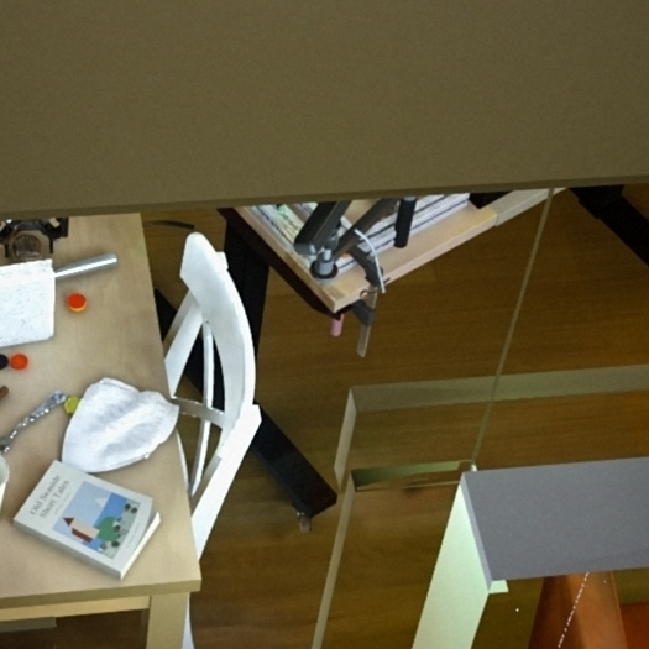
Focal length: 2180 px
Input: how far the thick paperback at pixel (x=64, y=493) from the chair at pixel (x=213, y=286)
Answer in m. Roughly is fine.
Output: 0.4 metres
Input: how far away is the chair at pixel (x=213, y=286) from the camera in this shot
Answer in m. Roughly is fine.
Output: 3.7 metres
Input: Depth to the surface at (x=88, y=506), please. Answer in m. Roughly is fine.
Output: 3.5 metres
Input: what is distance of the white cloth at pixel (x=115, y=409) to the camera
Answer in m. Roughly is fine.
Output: 3.6 metres
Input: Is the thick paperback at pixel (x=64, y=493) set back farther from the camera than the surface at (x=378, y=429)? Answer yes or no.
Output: No
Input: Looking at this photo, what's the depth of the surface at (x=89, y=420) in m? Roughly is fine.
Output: 3.6 metres
